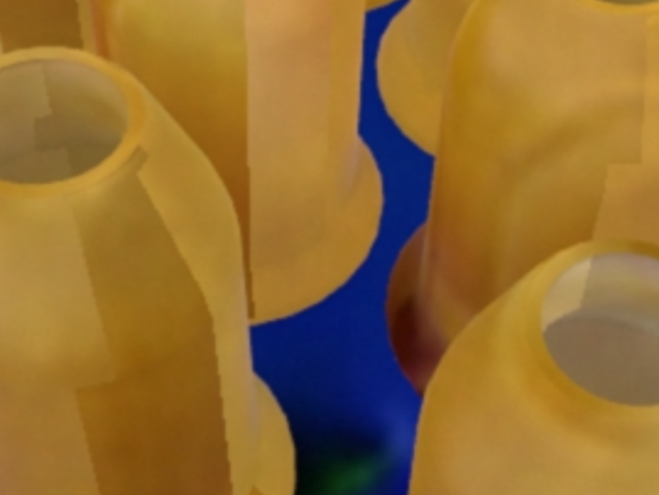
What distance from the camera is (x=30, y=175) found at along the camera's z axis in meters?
0.13

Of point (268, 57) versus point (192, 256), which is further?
point (268, 57)

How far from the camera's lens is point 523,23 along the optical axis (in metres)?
0.12

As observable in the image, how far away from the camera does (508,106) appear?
0.12 meters

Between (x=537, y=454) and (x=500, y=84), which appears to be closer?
(x=537, y=454)

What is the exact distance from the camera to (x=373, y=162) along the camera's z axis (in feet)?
0.57

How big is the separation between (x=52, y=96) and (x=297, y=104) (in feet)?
0.10

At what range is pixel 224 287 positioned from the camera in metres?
0.12

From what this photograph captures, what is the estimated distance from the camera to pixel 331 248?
6.42 inches

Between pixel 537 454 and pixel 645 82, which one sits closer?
pixel 537 454

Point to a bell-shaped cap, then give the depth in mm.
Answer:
(606, 390), 126 mm

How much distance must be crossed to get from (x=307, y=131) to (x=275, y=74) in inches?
0.41

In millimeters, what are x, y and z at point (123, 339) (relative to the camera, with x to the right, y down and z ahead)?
(-15, 7, 112)

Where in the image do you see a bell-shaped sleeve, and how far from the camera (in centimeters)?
[123, 236], 10.9 centimeters

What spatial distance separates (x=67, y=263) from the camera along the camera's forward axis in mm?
108

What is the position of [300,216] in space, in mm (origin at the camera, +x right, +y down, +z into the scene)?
(-3, -3, 157)

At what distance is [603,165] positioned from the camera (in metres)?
0.12

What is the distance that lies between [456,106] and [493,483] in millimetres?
40
